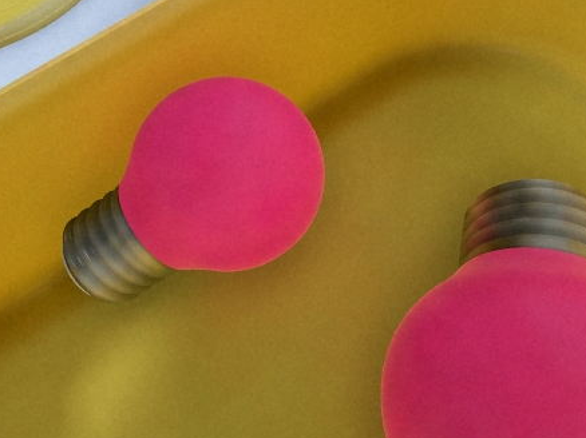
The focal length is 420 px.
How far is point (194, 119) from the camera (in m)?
0.076
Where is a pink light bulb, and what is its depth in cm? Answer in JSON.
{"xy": [182, 199], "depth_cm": 7.5}
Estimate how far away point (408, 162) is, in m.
0.112
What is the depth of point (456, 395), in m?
0.049
